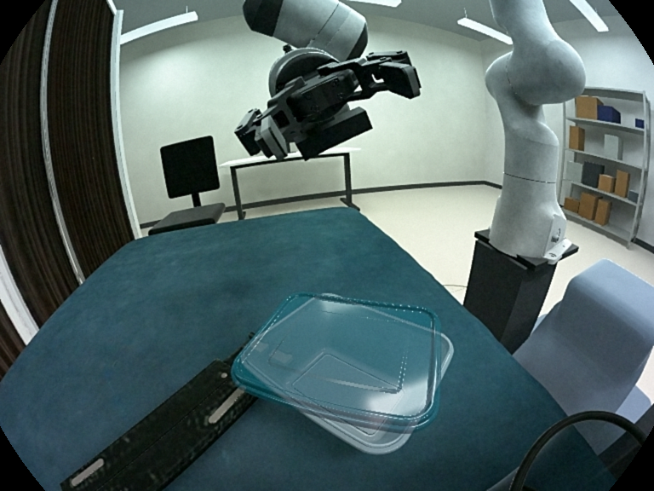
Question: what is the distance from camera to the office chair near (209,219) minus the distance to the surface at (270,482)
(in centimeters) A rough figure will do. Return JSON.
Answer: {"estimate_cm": 131}

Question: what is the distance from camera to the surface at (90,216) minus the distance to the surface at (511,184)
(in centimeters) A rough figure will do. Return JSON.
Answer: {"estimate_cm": 19}

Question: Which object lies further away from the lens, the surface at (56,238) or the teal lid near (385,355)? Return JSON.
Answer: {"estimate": "surface at (56,238)"}

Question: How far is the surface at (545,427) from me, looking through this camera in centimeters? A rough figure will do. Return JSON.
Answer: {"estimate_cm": 12}

